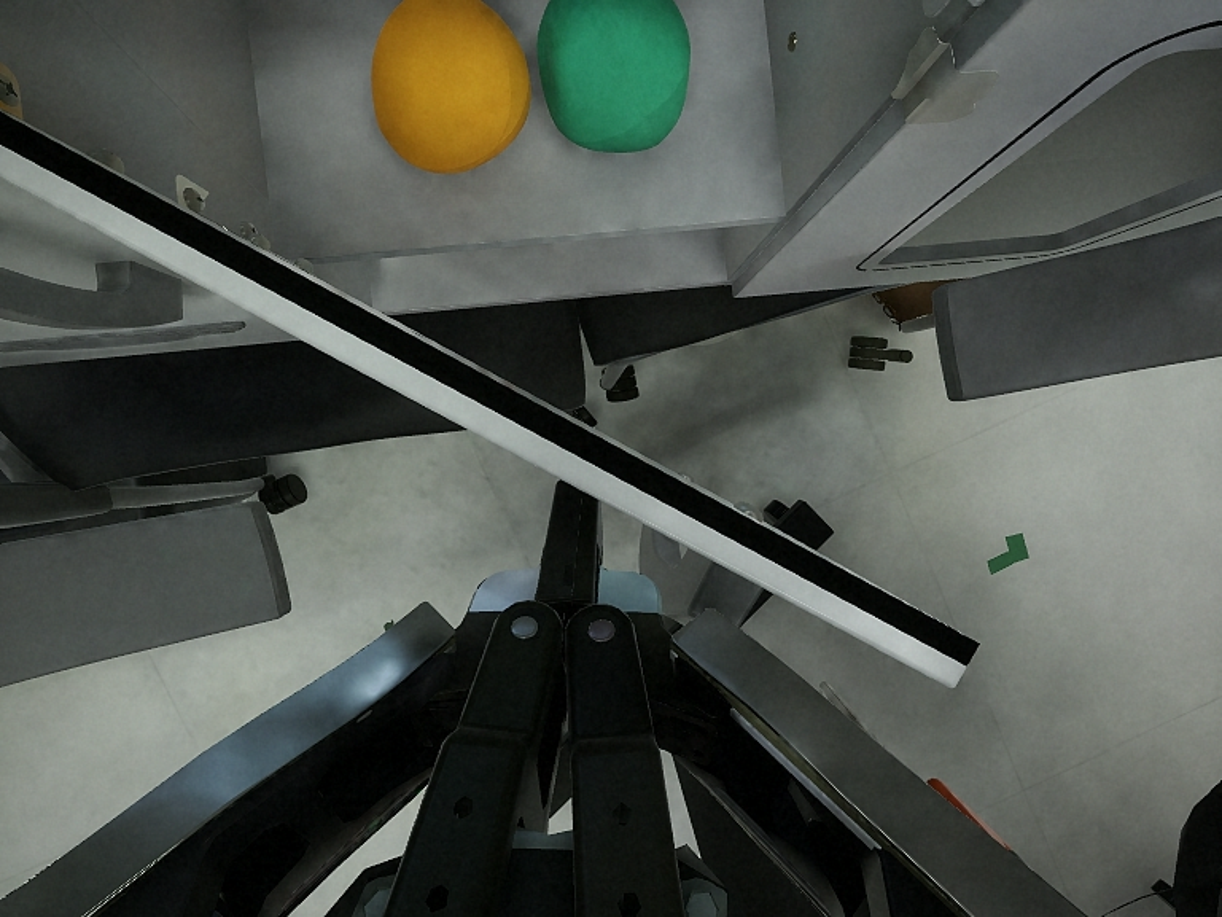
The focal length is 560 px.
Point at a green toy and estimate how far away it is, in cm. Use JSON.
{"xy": [624, 77], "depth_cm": 21.1}
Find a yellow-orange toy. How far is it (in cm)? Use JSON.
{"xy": [428, 93], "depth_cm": 20.4}
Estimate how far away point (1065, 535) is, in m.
0.941
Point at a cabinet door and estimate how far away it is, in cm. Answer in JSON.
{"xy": [158, 233], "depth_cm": 8.8}
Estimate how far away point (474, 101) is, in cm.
20.7
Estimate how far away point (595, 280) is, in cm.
36.9
